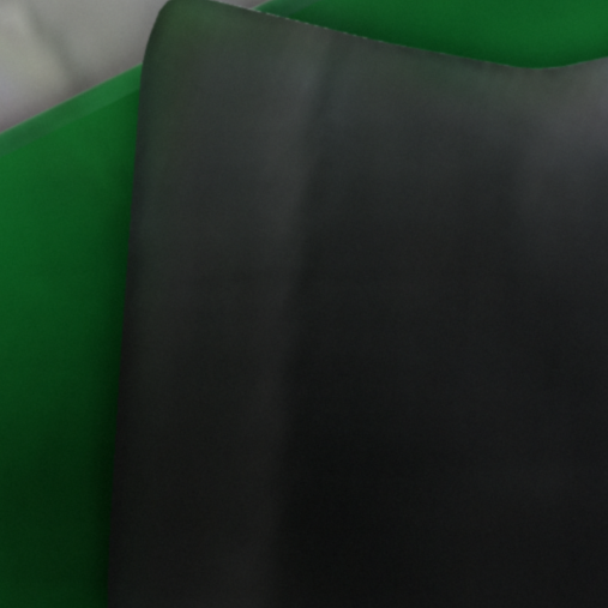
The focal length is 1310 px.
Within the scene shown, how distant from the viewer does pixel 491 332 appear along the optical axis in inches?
6.73

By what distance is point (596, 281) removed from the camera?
0.548 ft

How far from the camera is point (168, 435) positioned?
0.595 ft

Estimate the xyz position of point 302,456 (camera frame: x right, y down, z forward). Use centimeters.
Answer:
(0.0, 2.1, 18.0)

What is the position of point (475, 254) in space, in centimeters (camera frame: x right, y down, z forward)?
(2.2, -0.6, 16.8)

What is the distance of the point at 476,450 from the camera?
0.176 meters

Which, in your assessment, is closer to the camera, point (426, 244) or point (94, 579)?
point (426, 244)

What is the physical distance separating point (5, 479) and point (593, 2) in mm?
105

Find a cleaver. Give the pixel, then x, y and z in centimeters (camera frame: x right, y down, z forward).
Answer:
(362,405), at (0.8, 1.4, 17.6)

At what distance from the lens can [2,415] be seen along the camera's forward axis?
188 mm

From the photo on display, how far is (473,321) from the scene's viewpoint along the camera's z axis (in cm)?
17.1

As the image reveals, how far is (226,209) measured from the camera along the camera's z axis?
171mm

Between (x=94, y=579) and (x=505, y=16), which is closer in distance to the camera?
(x=505, y=16)

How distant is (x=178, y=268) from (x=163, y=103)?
0.022 m

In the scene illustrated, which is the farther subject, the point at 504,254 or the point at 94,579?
the point at 94,579

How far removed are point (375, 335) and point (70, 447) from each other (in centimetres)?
4.8

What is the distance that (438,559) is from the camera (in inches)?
7.14
